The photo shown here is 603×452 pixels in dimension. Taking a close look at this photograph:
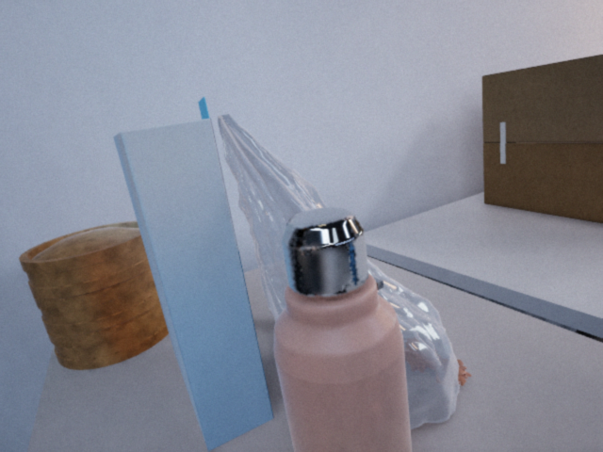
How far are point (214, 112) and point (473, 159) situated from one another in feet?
2.210

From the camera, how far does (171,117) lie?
617 millimetres

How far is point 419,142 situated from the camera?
88.2cm

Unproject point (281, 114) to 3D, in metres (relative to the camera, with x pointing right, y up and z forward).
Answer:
(-0.037, 0.206, 0.706)

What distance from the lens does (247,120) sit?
678 millimetres

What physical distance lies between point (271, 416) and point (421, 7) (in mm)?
839

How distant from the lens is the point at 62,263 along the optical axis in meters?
0.439

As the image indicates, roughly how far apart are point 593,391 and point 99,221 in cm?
64.1

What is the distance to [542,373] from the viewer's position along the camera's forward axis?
361mm

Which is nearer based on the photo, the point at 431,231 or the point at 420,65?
the point at 431,231

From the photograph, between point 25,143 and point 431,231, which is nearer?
point 25,143

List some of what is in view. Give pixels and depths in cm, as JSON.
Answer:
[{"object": "brown cardboard box", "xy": [513, 106], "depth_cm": 77.1}, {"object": "pink flask", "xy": [336, 371], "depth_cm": 21.0}]

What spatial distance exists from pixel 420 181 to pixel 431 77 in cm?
23.2

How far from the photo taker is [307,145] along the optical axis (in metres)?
0.744

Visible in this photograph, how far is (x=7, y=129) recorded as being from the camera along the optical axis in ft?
1.707

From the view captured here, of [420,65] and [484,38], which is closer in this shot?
[420,65]

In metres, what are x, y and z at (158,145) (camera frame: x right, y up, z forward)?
(-0.100, 0.056, 0.268)

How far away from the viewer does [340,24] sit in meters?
0.731
